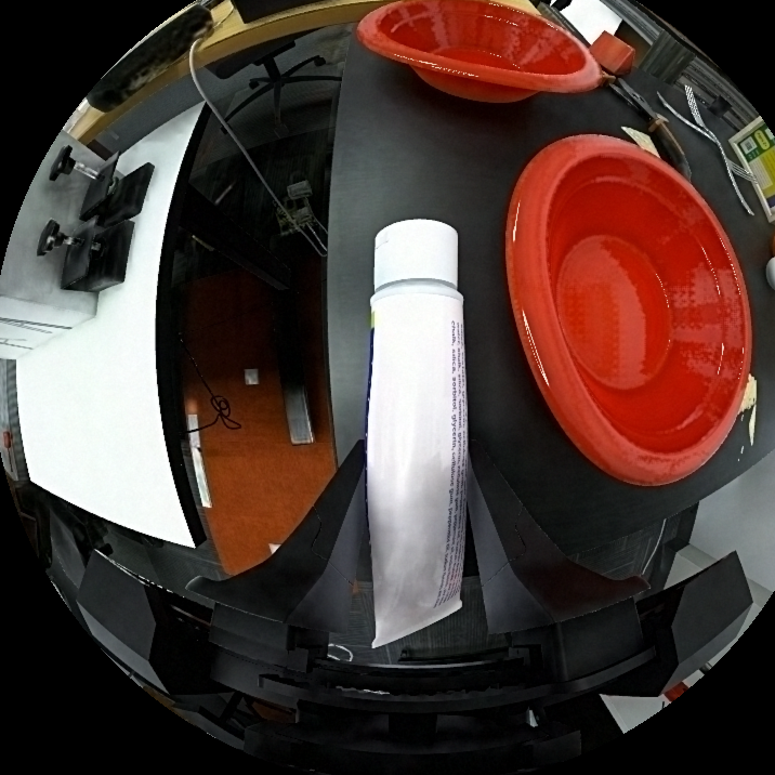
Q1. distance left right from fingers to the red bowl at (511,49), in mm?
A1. 84 right

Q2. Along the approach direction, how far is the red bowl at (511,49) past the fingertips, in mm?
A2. 204

